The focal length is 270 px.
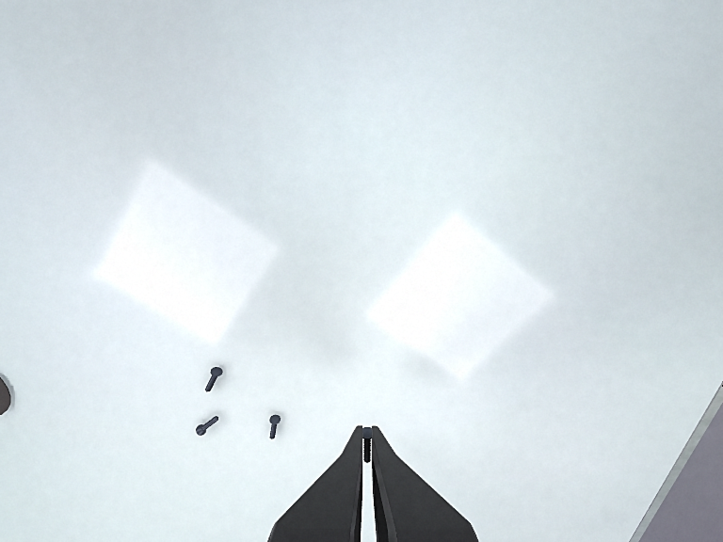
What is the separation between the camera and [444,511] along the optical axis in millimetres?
72

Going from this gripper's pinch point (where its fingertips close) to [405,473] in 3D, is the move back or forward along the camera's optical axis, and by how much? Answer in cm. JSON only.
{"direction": "back", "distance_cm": 4.8}

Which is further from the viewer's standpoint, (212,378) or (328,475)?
(212,378)

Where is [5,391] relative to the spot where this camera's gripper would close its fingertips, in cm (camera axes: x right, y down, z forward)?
(-24.0, -0.4, 4.3)

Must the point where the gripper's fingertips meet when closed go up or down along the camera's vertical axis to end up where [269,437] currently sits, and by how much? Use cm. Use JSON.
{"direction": "down", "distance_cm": 2.9}

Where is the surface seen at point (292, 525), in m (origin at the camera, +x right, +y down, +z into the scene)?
(-0.017, 0.062, 0.067)

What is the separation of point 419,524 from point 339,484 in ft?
0.091

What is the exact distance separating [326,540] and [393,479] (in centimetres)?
3.1

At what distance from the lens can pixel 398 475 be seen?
3.53 inches

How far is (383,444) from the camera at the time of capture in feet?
0.374

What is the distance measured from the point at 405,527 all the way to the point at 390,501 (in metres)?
0.011

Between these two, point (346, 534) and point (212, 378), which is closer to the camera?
point (346, 534)

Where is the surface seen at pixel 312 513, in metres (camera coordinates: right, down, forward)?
(-0.013, 0.063, 0.071)

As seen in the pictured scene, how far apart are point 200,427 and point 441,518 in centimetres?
17.9

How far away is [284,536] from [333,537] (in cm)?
1.1

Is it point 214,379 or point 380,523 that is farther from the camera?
point 214,379

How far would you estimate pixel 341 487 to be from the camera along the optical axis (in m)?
0.083

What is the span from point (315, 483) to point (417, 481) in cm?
3.2

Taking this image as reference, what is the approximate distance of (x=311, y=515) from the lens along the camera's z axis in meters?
0.070

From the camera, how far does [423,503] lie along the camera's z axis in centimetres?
7.5

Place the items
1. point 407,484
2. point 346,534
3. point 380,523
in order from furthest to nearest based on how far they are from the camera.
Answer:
point 380,523 > point 407,484 > point 346,534

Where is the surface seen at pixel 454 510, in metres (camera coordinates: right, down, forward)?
(0.025, 0.063, 0.072)

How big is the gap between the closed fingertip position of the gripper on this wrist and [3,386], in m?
0.243

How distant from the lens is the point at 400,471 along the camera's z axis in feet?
0.302

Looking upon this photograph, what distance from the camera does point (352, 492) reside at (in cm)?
8.0

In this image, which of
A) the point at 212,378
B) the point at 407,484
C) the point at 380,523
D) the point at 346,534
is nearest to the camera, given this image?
the point at 346,534

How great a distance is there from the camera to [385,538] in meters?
0.103
